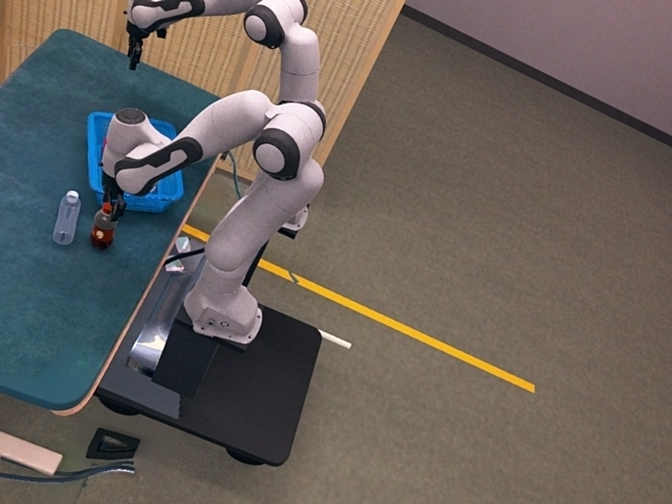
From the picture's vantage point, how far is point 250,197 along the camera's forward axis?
65.62 inches

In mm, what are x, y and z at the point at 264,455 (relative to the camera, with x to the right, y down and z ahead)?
(-241, 690, 2411)

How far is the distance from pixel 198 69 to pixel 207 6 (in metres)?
1.12

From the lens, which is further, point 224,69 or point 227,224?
point 224,69

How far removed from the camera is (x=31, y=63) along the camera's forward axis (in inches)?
94.39

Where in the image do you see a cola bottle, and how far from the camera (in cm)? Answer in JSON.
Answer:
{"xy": [102, 228], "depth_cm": 194.2}

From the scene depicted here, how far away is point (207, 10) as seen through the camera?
198.9 cm

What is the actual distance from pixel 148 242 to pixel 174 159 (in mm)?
563

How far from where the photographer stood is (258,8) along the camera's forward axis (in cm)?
187.9

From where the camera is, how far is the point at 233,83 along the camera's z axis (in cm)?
313.0

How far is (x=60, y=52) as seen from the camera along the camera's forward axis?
248.7 centimetres

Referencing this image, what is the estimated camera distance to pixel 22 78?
2336mm

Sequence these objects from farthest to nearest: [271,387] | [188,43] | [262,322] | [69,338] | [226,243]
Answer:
[188,43] > [262,322] > [271,387] > [69,338] > [226,243]

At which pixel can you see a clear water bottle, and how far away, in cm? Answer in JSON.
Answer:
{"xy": [69, 205], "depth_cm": 200.4}

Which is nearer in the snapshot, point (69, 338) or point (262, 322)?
point (69, 338)

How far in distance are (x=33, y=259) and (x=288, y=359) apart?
3.565ft

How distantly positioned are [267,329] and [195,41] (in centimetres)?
124.2

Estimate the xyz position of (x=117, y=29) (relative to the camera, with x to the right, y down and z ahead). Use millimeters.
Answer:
(-895, -911, 2921)

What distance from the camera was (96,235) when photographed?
1.97 metres
